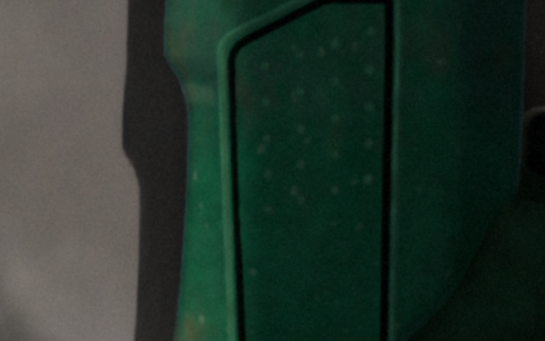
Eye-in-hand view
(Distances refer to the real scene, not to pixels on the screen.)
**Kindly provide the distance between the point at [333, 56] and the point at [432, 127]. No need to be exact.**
2 centimetres

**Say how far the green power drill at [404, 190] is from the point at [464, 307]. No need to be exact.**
3 centimetres

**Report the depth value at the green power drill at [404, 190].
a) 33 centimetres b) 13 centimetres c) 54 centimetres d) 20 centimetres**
d

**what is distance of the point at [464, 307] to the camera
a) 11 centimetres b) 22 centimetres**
b

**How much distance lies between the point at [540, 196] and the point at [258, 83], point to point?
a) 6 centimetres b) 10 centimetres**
a

